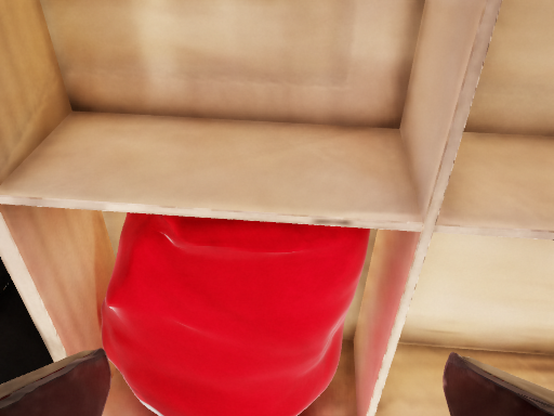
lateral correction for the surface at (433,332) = right
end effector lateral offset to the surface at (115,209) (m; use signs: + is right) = -0.039
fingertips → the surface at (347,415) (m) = 0.092
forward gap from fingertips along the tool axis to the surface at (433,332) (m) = 0.062
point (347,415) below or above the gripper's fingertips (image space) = below
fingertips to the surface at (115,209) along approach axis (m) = 0.022
